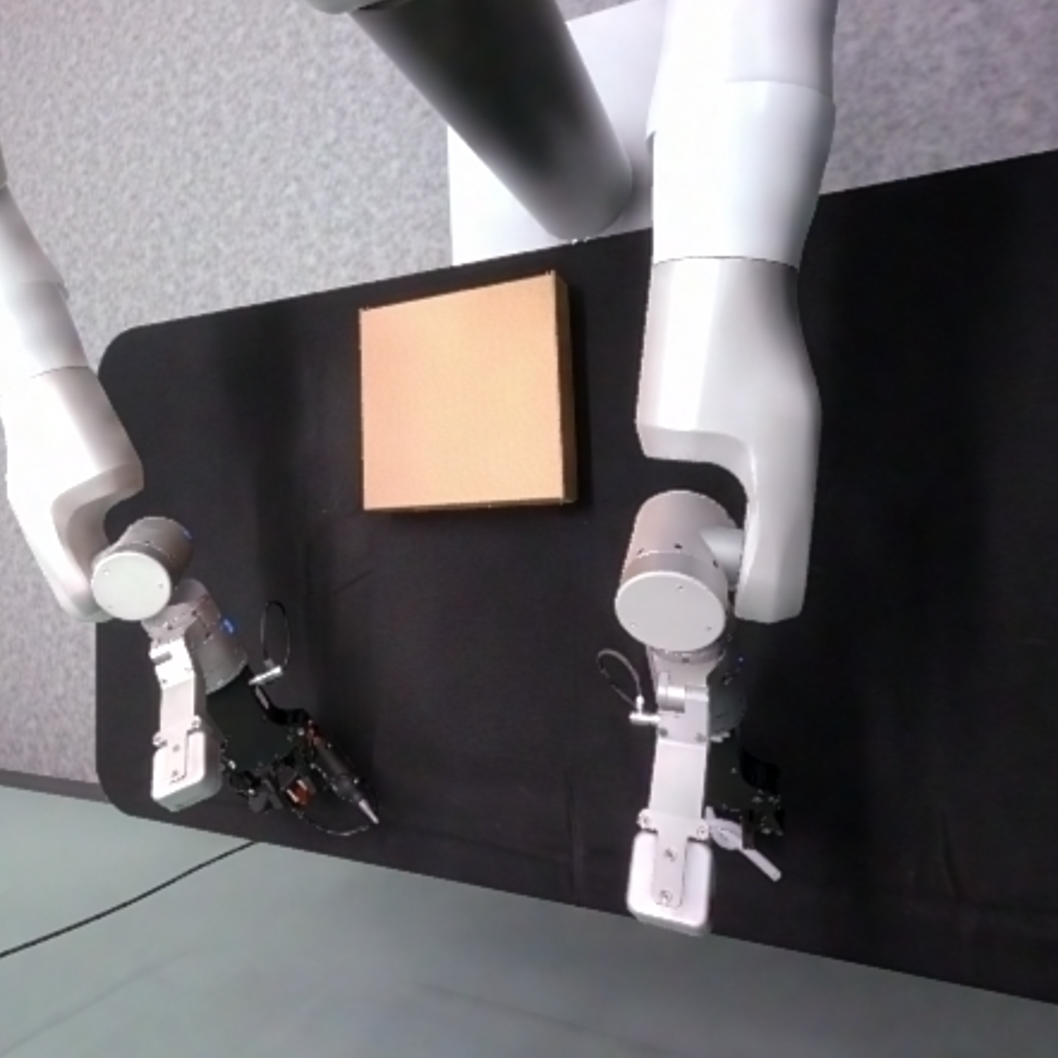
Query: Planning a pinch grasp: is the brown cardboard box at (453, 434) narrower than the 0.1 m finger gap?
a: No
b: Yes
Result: a
